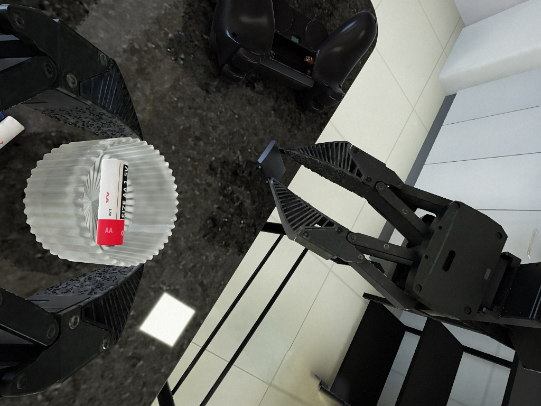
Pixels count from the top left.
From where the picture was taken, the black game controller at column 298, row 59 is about 30 centimetres away.
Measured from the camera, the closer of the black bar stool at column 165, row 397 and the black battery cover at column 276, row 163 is the black battery cover.
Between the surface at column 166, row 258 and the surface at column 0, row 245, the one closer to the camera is the surface at column 0, row 245.
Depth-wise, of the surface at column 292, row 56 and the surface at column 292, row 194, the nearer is the surface at column 292, row 194.
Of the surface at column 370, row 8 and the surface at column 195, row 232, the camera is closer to the surface at column 195, row 232.
